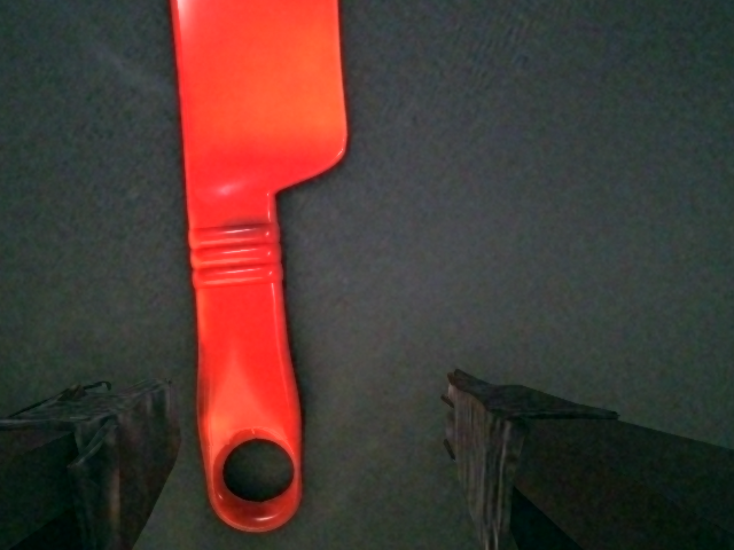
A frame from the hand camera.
Depth of the red knife at (255, 107) from the viewer (mm)?
Answer:
127
Range to point (576, 235) (mm)?
Answer:
141
What's the 3D distance the red knife at (255, 107) to point (180, 390) (mm)?
Answer:
74
